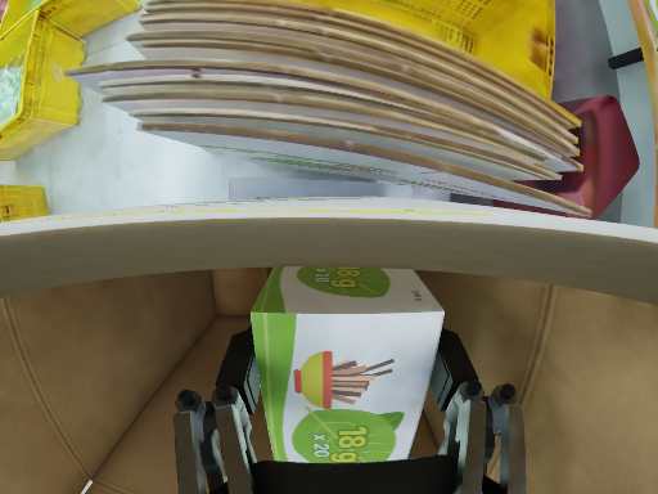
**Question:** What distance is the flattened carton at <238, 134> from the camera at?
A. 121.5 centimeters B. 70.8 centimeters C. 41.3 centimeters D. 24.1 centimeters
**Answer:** D

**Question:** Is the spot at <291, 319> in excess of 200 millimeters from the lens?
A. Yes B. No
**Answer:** B

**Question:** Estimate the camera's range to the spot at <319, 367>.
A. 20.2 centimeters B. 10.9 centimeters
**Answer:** B

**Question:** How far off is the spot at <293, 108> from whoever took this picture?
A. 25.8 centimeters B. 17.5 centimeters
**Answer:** A

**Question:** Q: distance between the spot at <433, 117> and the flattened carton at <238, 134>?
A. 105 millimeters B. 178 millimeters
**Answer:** B

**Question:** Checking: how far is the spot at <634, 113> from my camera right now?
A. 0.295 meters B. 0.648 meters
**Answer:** B

